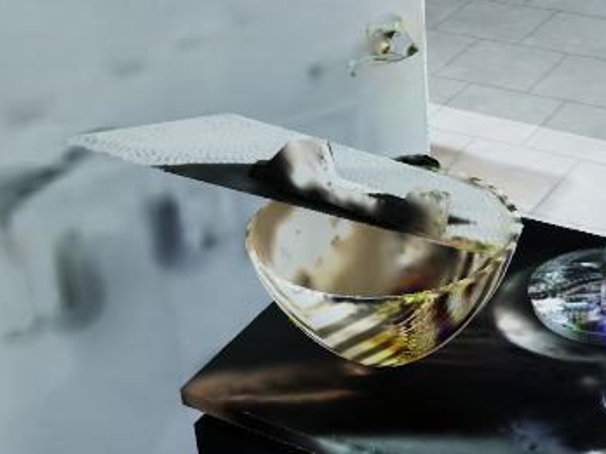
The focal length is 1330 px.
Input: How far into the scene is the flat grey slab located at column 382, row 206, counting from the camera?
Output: 1.42 m
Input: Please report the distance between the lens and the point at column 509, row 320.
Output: 1.53 m
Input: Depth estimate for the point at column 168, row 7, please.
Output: 1.73 m
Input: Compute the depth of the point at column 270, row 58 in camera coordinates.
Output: 1.83 m
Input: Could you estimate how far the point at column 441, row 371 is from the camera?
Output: 1.46 m
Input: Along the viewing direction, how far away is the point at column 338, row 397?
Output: 1.44 m
